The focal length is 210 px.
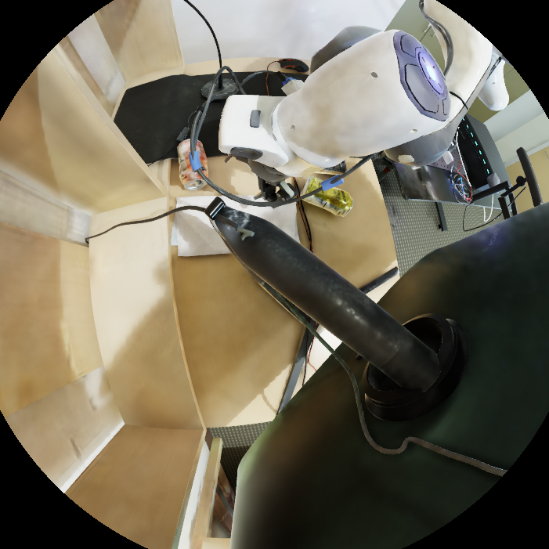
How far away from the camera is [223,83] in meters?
0.47

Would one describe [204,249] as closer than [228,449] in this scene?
Yes

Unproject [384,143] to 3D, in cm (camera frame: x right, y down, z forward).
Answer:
(7.8, -9.1, 11.7)

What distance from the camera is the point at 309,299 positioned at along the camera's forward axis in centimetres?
16.7

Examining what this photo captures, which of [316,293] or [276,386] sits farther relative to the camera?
[276,386]

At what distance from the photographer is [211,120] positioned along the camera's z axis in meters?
0.48

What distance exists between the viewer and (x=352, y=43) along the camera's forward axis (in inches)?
3.48

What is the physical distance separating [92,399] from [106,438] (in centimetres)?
12.1

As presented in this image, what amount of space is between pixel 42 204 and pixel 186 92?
543 millimetres

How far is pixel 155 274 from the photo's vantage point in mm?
434

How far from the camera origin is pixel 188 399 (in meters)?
0.43

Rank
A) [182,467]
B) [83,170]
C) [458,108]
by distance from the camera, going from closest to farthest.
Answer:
[458,108] → [83,170] → [182,467]

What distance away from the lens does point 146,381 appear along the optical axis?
416 millimetres

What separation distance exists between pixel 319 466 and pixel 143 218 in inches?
22.05

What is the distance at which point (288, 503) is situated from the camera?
125 millimetres

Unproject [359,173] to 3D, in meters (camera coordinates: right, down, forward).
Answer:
(0.243, -0.287, 0.531)

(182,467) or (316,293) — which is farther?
(182,467)

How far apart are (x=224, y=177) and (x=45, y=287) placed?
489mm

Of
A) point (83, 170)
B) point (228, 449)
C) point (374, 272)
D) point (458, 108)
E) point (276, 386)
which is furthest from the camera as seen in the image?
point (228, 449)

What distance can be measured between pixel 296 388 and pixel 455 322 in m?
0.41

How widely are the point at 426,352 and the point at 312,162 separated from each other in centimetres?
19.0

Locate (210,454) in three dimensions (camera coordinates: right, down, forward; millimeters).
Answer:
(-403, 1146, 977)

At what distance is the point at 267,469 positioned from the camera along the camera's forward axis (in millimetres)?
211
